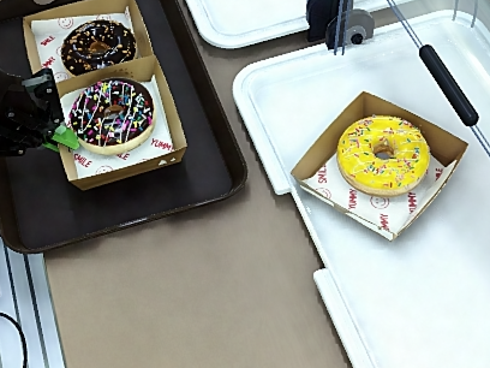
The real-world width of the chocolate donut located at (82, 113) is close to 9cm.
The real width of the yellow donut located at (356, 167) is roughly 9cm.
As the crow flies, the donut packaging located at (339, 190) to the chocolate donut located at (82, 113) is 29cm.
